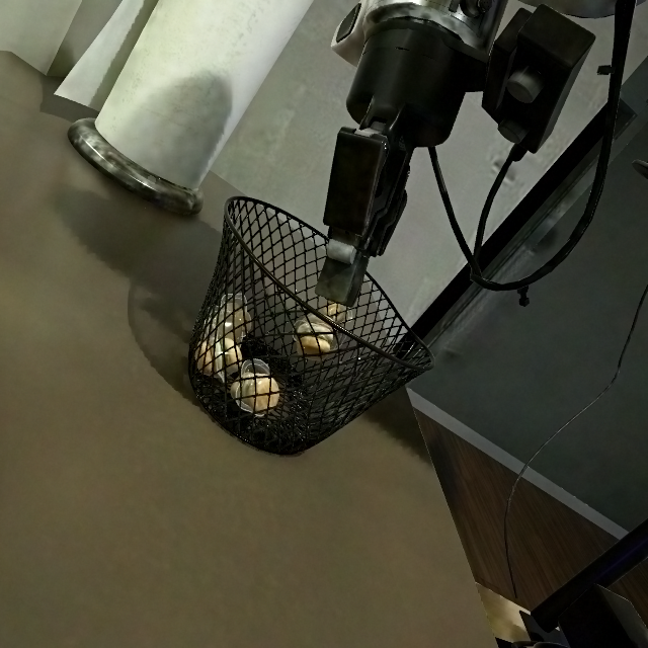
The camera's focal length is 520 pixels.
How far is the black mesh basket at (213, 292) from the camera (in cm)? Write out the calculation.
Physical size: about 14.3 cm
Edges: (218, 252), (350, 422)
Size in the image = sqrt((350 - 218)^2 + (422 - 252)^2) = 215 px
Depth = focal length * physical size / size in the image = 520 * 14.3 / 215 = 34.6 cm
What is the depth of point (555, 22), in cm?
27.8
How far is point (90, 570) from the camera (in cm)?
21.3
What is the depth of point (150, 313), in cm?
40.1
